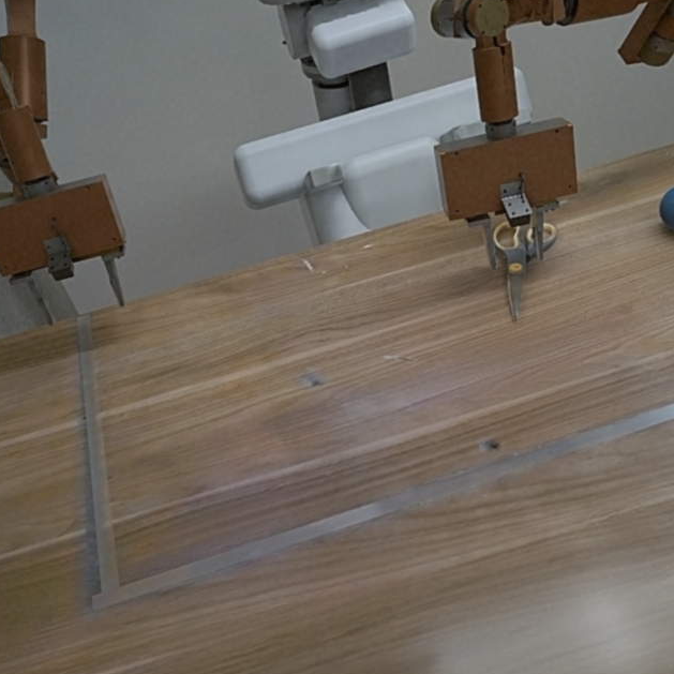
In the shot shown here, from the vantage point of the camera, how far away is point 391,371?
3.279ft

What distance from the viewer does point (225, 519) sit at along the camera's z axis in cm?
87.7

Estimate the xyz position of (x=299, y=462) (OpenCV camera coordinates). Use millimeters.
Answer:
(-40, 135, 918)

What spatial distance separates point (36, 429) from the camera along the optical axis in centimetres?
103.3

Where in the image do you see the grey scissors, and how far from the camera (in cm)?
(519, 256), 110.1 cm

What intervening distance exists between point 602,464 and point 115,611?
0.496m

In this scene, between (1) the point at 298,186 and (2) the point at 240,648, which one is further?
(1) the point at 298,186

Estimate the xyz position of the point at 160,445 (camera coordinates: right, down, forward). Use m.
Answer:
(-0.202, 0.124, 0.975)

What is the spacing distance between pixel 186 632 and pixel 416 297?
508 millimetres

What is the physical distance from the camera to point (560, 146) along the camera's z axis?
1002mm

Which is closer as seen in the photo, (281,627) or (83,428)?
(281,627)

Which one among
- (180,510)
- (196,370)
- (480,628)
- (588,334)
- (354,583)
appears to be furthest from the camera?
(196,370)

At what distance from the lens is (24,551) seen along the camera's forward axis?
2.927ft

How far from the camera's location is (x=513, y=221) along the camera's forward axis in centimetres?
100.5

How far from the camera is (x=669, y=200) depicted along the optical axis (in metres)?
1.072

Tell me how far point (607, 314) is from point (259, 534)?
1.567 ft

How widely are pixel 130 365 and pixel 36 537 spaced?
0.264 metres

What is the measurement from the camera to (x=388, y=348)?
1.030 m
